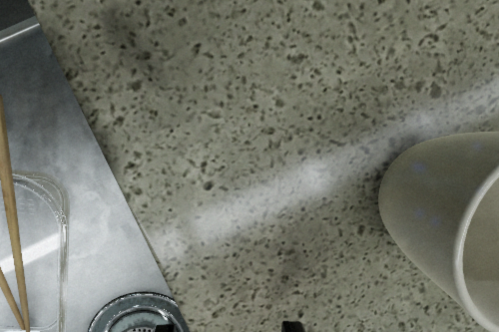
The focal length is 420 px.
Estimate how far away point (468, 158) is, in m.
0.181
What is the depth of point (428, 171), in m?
0.199
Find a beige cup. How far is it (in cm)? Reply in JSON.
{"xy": [477, 216], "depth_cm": 25.4}
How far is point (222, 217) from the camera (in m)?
0.247
